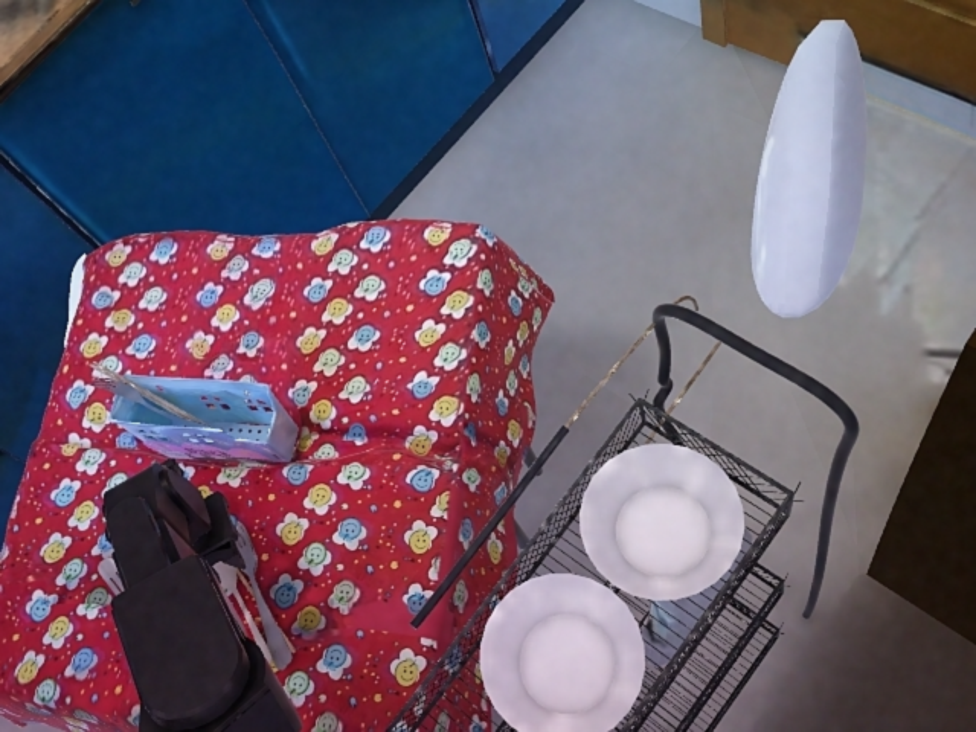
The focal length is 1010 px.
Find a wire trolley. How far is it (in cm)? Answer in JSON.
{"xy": [676, 313], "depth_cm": 100.6}
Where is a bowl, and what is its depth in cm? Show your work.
Pixel: (679, 499)
Endpoints: (579, 522), (743, 522)
Size in pixels = 743 − 579 = 164 px
Real size ≈ 16.0 cm
Distance = focal length × real size / size in pixels = 1010 × 16.0 / 164 = 98.5 cm
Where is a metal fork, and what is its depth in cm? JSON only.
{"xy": [122, 391], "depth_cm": 124.8}
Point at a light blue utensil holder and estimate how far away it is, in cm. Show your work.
Pixel: (226, 444)
Endpoints: (110, 412), (297, 426)
Size in pixels = √((297 − 110)² + (426 − 412)²) = 188 px
Real size ≈ 22.7 cm
Distance = focal length × real size / size in pixels = 1010 × 22.7 / 188 = 122.0 cm
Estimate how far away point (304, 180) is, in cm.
201.6
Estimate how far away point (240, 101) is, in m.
1.77
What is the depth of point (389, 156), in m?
2.19
